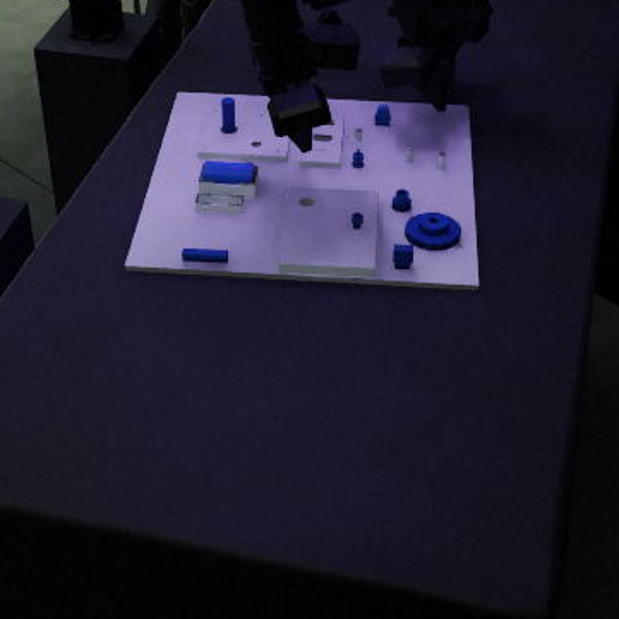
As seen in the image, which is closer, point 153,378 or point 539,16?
point 153,378

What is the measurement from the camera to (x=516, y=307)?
4.275ft

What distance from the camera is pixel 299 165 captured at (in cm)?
149.6

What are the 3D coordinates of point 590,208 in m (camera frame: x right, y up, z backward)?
(0.327, 0.118, -1.442)

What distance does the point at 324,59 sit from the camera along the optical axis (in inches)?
51.86

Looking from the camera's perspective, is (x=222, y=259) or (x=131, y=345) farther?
(x=222, y=259)

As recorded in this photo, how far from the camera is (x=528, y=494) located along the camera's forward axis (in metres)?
1.092

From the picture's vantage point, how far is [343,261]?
1.327 metres

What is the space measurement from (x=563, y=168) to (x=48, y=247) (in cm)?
62.4

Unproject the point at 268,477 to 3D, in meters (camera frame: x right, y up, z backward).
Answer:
(-0.037, -0.152, -1.107)

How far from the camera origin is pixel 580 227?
141.2 cm

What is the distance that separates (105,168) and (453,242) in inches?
17.36

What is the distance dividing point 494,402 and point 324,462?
0.604ft

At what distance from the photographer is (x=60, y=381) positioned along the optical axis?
3.941 feet

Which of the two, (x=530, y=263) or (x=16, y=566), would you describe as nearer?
(x=16, y=566)

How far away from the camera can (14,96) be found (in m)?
3.121

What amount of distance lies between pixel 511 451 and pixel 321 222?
380 mm
